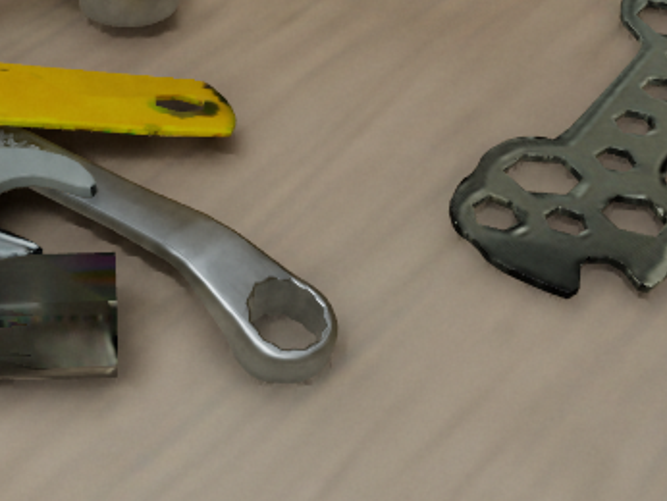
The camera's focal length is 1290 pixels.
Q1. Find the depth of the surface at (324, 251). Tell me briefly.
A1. Maybe 285 millimetres.

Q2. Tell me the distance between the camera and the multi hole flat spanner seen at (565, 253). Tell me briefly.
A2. 287 millimetres or so.

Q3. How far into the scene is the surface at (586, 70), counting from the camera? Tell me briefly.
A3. Looks like 344 millimetres.

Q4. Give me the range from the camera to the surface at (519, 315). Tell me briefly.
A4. Roughly 279 millimetres.

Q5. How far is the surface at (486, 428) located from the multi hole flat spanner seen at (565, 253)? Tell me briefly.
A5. Around 51 millimetres.

